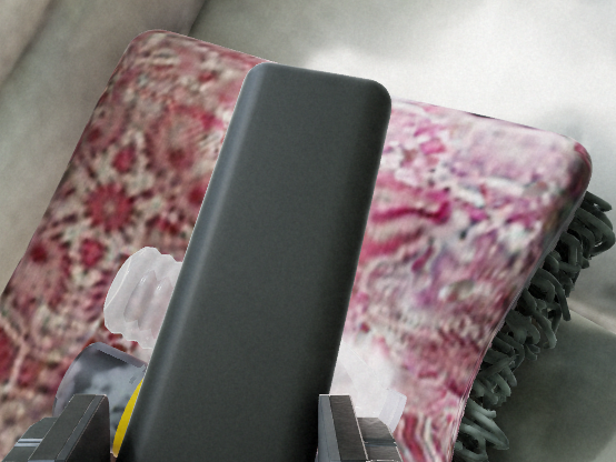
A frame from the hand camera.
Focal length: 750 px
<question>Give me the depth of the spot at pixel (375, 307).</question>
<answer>49.4 cm</answer>
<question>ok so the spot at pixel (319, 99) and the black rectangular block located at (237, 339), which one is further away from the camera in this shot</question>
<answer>The spot at pixel (319, 99)</answer>
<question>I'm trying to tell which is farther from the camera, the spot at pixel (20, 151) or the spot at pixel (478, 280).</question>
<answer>The spot at pixel (20, 151)</answer>
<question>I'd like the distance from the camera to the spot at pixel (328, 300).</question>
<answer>16.4 cm</answer>
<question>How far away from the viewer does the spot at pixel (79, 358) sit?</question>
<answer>44.9 cm</answer>
